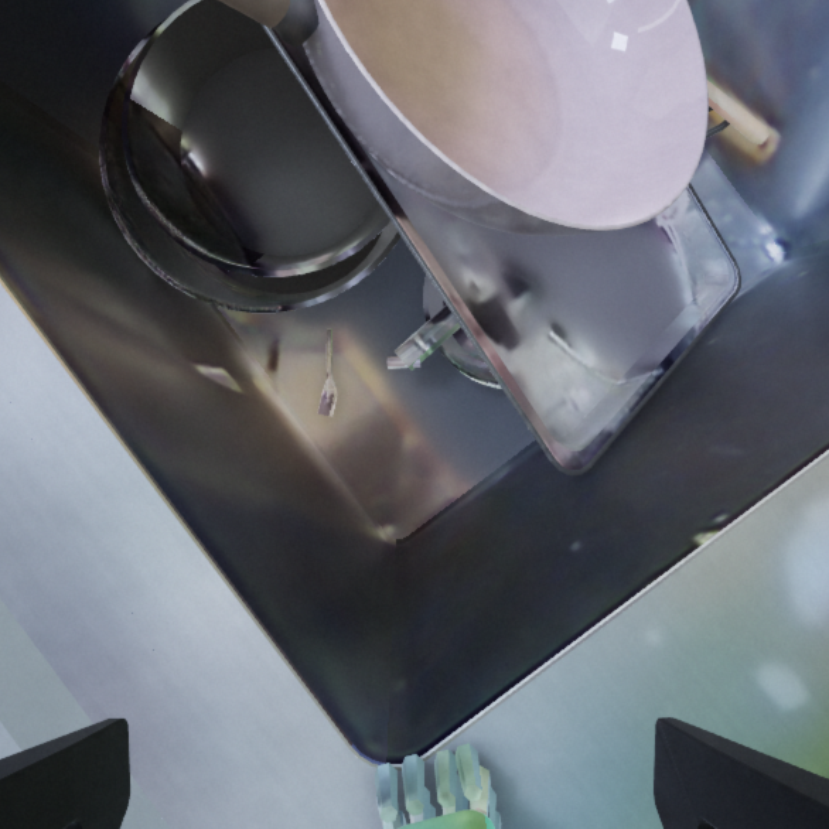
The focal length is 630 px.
Moving straight along its axis, the tool tip reaches the level of the green scrub brush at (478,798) after 12 cm.
Compared with the jaws, the green scrub brush is off to the right.
The axial distance from the jaws to the spot at (335,436) is 44 cm.
To center on the spot at (335,436), the arm must translate left.
Judging by eye, the spot at (256,593) is 27 cm from the camera.
